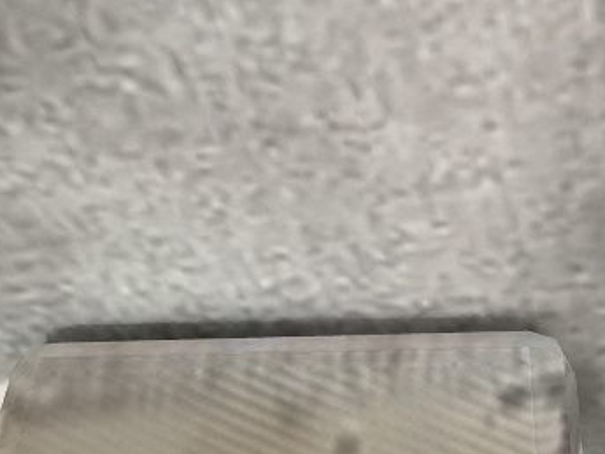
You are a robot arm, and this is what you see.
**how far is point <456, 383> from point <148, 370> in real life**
40 millimeters

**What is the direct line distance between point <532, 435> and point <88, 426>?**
55 millimeters

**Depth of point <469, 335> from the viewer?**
160 millimeters

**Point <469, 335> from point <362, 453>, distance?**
23 millimeters

